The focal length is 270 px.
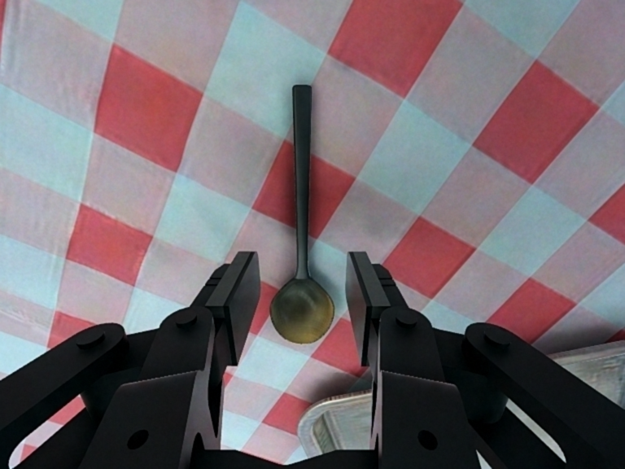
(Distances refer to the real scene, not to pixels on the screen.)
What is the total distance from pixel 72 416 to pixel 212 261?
0.191 meters

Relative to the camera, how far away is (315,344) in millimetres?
181

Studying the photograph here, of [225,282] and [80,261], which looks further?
[80,261]

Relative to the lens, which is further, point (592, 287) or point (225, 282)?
point (592, 287)

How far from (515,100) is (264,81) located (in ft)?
0.376

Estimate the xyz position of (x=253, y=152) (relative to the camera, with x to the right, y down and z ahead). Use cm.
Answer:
(-2.9, -4.0, 13.1)

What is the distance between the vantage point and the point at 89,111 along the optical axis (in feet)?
0.406

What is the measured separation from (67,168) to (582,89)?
0.247m

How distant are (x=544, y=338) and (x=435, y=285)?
0.088 m

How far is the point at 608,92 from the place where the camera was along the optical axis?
12.1 centimetres

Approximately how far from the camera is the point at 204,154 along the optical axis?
0.431ft

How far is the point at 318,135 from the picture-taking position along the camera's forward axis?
0.128 metres

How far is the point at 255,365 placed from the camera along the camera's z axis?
0.615ft

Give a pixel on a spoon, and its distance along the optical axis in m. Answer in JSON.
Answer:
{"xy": [313, 309], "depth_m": 0.162}

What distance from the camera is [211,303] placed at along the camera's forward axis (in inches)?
2.89

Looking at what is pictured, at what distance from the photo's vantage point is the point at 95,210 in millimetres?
143

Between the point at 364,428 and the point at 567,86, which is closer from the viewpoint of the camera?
the point at 567,86

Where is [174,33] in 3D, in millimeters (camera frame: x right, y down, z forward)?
(-58, -84, 112)
